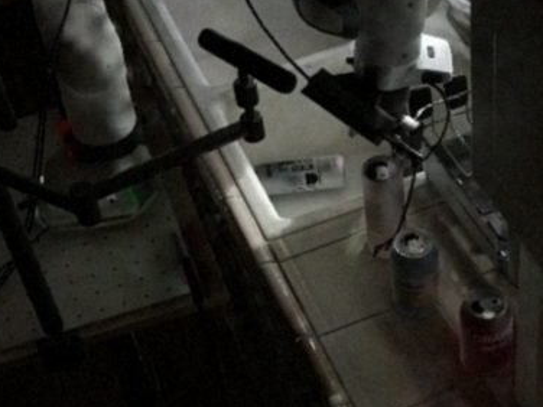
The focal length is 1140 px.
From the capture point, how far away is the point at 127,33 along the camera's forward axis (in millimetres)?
2556

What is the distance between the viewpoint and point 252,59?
1.49 meters

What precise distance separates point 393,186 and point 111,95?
21.06 inches

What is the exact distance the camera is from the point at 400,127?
160.7cm

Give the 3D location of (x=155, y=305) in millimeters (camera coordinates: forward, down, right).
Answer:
(1896, 168, -192)

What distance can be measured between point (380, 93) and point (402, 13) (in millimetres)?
140

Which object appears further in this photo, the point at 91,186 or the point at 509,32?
the point at 91,186

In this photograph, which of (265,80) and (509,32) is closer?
(509,32)

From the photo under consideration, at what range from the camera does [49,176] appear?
1988 mm

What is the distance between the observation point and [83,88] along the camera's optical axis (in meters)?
1.75

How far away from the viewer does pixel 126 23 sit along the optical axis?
2535 millimetres

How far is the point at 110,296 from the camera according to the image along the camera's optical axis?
6.277 feet

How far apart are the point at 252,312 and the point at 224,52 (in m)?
0.68

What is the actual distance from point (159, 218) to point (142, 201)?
47 mm

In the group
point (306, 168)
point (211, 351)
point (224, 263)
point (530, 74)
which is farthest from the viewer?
point (224, 263)

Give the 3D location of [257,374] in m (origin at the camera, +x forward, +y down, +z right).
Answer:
(2.341, 0.349, -0.028)

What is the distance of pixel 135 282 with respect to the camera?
193.0 centimetres
